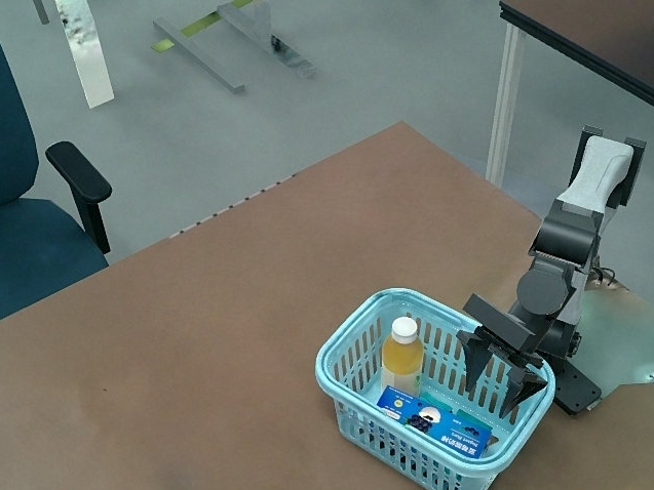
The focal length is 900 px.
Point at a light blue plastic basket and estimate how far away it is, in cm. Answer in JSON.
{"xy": [476, 472], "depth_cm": 123.1}
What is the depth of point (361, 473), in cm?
143.0
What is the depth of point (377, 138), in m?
2.00
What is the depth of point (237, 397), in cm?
153.6
